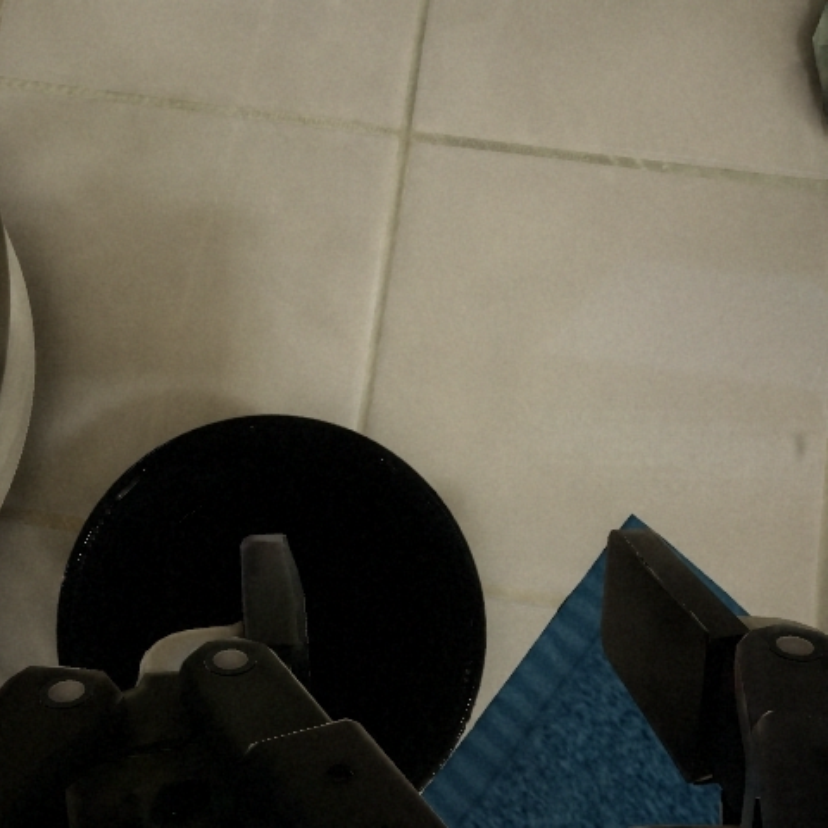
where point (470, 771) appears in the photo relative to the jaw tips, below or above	Below.
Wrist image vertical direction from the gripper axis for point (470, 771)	Down.
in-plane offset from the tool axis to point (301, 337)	Left: 0.8 inches and up: 0.8 inches.
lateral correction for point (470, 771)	Right: 0.7 inches.
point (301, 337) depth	10.0 inches.
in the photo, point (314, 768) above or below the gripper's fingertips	Below.
